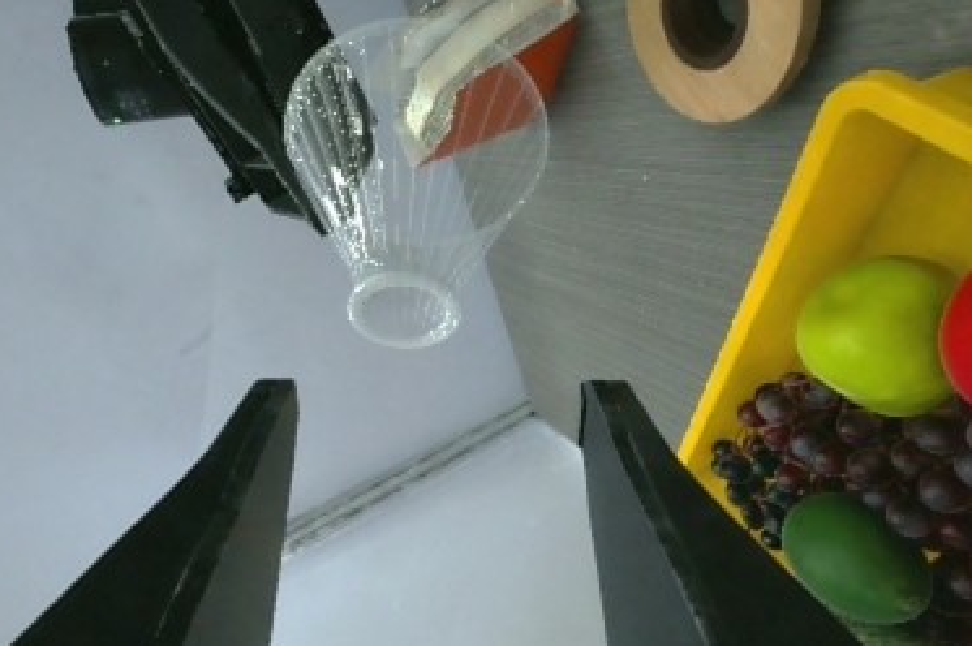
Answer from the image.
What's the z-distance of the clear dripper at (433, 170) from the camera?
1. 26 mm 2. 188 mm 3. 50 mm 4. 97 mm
2.
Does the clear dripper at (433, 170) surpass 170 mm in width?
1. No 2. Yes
1.
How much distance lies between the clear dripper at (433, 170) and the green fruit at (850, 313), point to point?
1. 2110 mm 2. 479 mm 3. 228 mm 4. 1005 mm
3.
